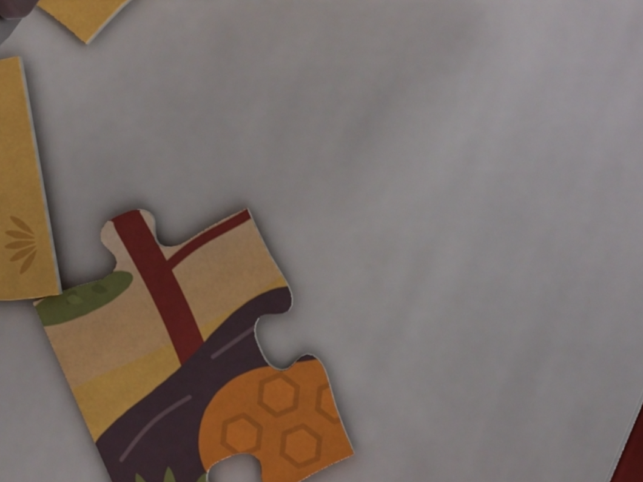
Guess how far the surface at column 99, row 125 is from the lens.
About 20.3 centimeters.
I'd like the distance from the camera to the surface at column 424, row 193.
About 19.7 centimeters.
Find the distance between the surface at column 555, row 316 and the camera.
About 19.6 centimeters.
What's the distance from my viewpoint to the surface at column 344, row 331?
About 20.0 centimeters.
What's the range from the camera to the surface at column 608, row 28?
About 19.2 centimeters.
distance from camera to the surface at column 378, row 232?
About 19.8 centimeters.
